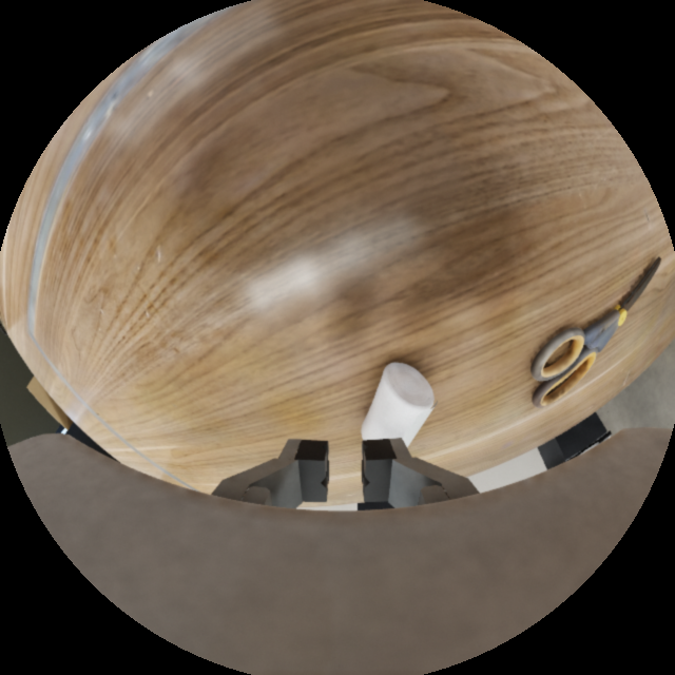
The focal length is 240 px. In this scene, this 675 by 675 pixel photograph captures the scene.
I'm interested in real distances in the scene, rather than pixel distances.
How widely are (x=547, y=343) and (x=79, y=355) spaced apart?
1.319 ft

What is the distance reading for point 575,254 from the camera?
0.085 metres

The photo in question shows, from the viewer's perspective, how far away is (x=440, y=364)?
0.431 feet

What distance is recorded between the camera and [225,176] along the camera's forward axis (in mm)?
76

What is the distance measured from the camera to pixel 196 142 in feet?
0.214

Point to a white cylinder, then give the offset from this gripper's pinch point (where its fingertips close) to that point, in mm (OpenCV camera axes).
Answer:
(386,413), offset (22, -6, 33)

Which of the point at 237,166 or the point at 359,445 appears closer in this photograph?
the point at 237,166

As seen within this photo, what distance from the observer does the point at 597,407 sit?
0.600ft

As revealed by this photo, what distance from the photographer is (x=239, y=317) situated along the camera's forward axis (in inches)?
4.55

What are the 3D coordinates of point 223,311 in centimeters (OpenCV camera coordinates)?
(-5.9, -1.3, 11.4)

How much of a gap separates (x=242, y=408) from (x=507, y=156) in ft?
0.709

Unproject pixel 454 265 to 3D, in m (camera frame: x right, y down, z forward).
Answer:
(0.053, -0.033, 0.097)

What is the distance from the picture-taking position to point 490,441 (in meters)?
0.191

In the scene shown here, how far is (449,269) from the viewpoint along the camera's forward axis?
0.323 ft

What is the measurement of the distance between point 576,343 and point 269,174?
21.5cm

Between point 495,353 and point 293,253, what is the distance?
129mm

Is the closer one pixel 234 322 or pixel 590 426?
pixel 234 322

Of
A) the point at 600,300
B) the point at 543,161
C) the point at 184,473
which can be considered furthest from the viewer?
the point at 184,473
